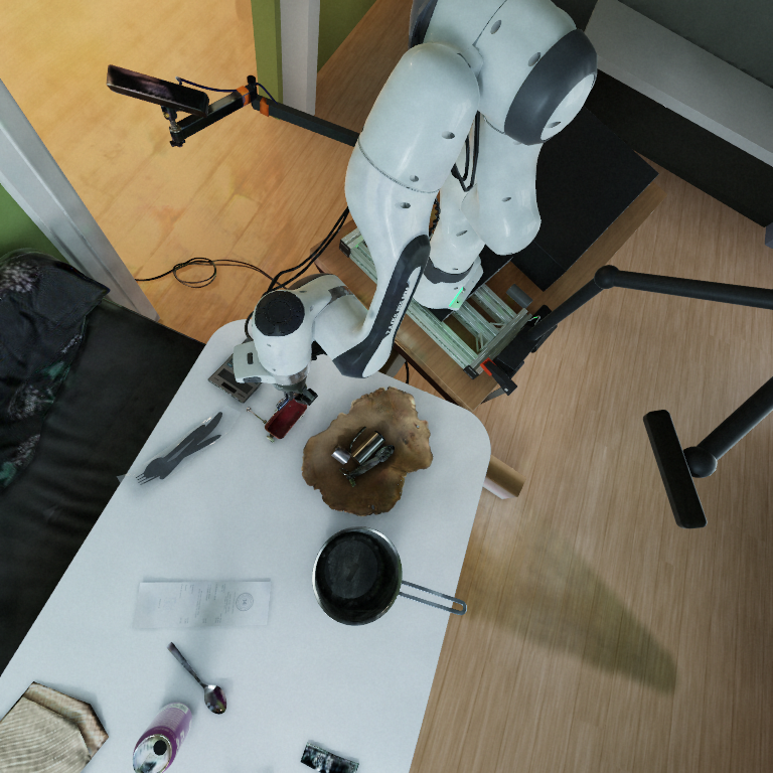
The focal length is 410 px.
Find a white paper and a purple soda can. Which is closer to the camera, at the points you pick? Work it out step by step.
White paper: at (197, 610), depth ≈ 80.6 cm
Purple soda can: at (164, 745), depth ≈ 64.4 cm
Depths: 64.4 < 80.6
Answer: purple soda can
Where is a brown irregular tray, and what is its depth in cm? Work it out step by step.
Position in the image: (320, 465)
Edge pixels: (322, 498), (417, 415)
Size in the image = sqrt((417 - 322)^2 + (498 - 415)^2) = 126 px
True size ≈ 28.7 cm
Distance from the camera = focal length * true size / size in the image = 410 * 28.7 / 126 = 93.4 cm
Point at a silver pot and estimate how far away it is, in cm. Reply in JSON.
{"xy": [359, 555], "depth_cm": 89.7}
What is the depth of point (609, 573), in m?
1.772
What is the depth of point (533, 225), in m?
0.714
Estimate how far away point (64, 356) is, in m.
1.073
